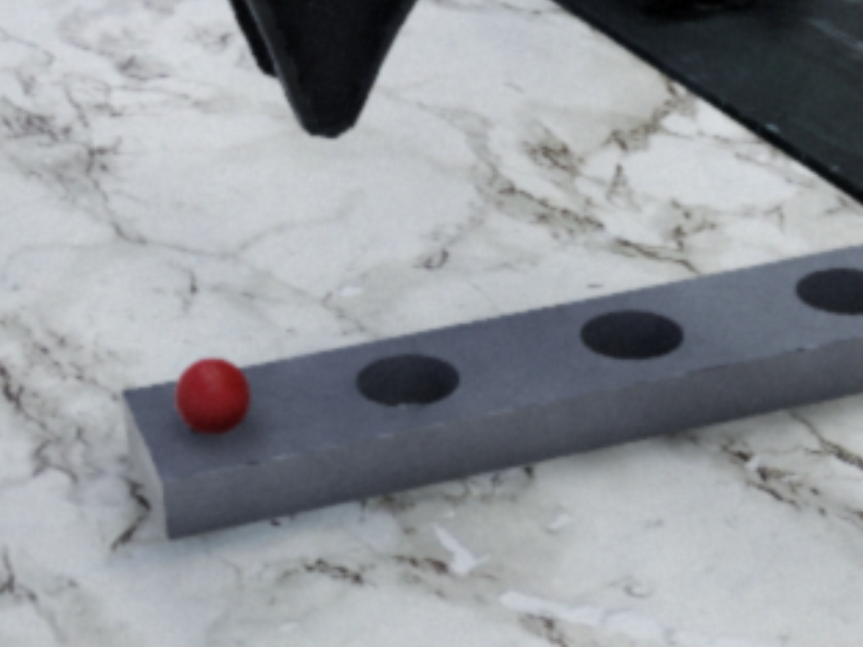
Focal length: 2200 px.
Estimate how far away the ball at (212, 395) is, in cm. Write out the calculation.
Actual span ≈ 1.8 cm
Edge pixels: (212, 356), (212, 433)
Apparent span = 433 - 356 = 77 px
Depth = focal length · actual span / apparent span = 2200 · 1.8 / 77 = 51.4 cm
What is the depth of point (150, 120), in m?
0.739
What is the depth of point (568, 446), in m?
0.520
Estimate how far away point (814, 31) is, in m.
0.756
